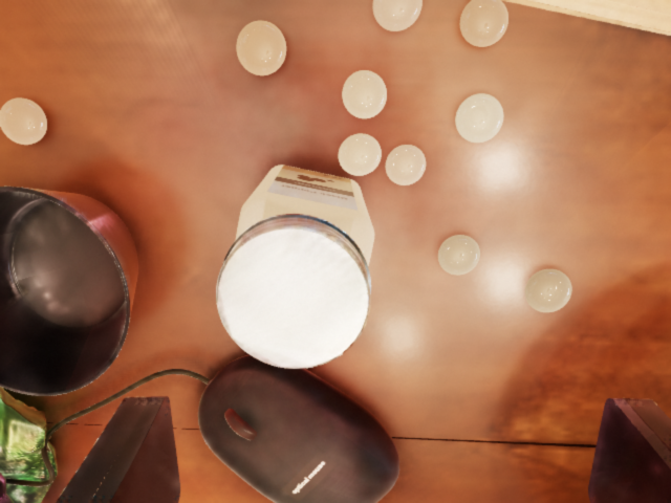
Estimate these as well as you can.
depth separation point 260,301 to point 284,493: 4.2 in
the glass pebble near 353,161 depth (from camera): 9.2 in
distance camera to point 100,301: 10.3 in
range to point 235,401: 10.0 in
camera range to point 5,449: 10.5 in
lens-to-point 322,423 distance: 9.9 in
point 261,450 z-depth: 9.9 in
